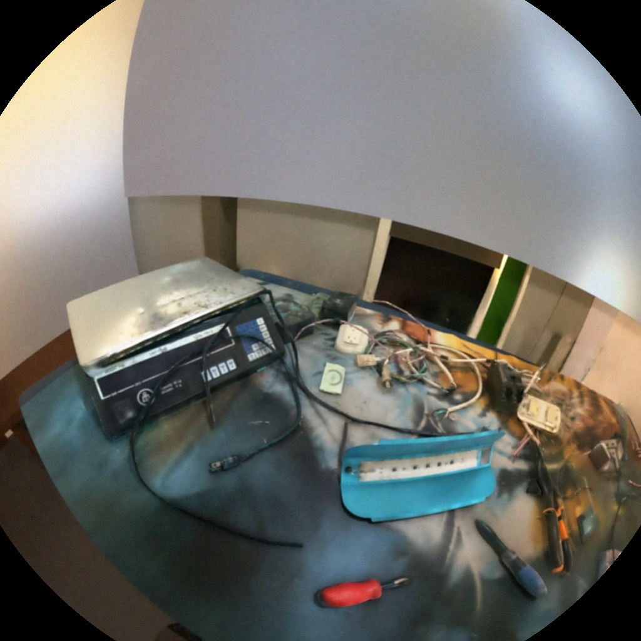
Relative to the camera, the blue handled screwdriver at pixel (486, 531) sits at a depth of 0.202 metres.
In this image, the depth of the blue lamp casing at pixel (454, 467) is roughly 0.287 metres.
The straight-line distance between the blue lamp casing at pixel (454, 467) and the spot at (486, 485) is 0.061 metres.
